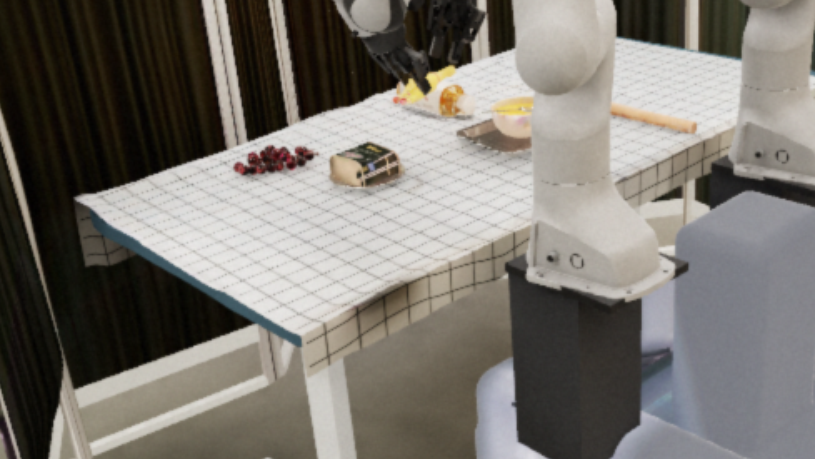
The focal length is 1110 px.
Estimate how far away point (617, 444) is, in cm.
174.4
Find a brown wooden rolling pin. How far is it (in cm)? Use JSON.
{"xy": [625, 112], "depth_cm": 216.2}
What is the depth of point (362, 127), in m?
2.25
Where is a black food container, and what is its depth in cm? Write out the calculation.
Position in the image: (360, 174)
Opposite edges: (333, 177), (396, 152)
Span in pixels = sqrt((396 - 333)**2 + (177 - 152)**2) = 68 px
Real span ~ 12.2 cm
Depth = focal length * real span / span in pixels = 1110 * 12.2 / 68 = 199.1 cm
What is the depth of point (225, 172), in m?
2.09
